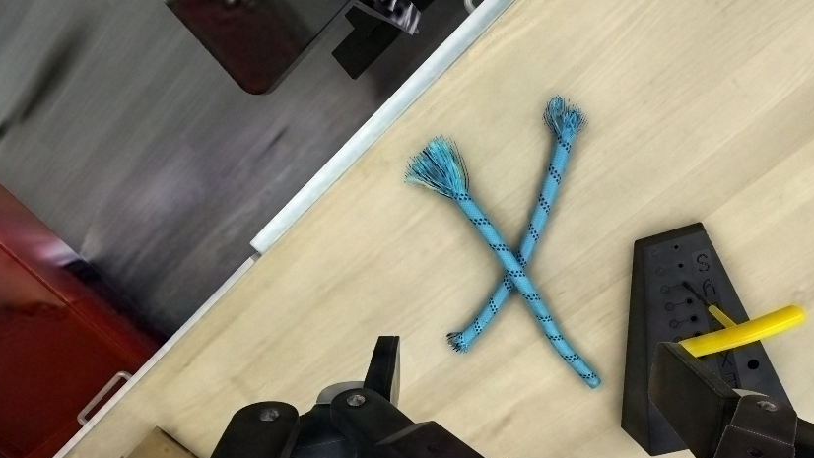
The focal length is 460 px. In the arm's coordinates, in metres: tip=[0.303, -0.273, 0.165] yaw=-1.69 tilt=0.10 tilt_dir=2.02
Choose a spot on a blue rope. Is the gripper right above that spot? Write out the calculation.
Blue rope: at (451, 182)
Where the gripper would land: (498, 208)
Error right in the picture ~ -0.041 m
Error up in the picture ~ 0.023 m
Picture right, in the arm's axes = (cos(yaw), sin(yaw)) = (cos(-1.69), sin(-1.69)) = (-0.119, -0.993)
Picture up, in the arm's axes = (-sin(yaw), cos(yaw)) = (0.993, -0.119)
Move = error right * picture right + error up * picture up = -0.041 * (-0.119, -0.993) + 0.023 * (0.993, -0.119) = (0.028, 0.038) m
Goal = tip + move = (0.303, -0.273) + (0.028, 0.038) = (0.331, -0.235) m
Length of the move = sqrt(0.028**2 + 0.038**2) = 0.047 m
Lined up (within 0.02 m)? 0.047 >= 0.02, so no
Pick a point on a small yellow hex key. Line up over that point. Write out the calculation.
Small yellow hex key: at (792, 315)
Where the gripper would land: (498, 208)
Error right in the picture ~ 0.189 m
Error up in the picture ~ -0.037 m
Picture right, in the arm's axes = (cos(yaw), sin(yaw)) = (cos(-1.69), sin(-1.69)) = (-0.119, -0.993)
Picture up, in the arm's axes = (-sin(yaw), cos(yaw)) = (0.993, -0.119)
Move = error right * picture right + error up * picture up = 0.189 * (-0.119, -0.993) + (-0.037) * (0.993, -0.119) = (-0.059, -0.183) m
Goal = tip + move = (0.303, -0.273) + (-0.059, -0.183) = (0.244, -0.456) m
Length of the move = sqrt((-0.059)**2 + (-0.183)**2) = 0.192 m
Lined up to begin with (within 0.02 m)? 0.192 >= 0.02, so no
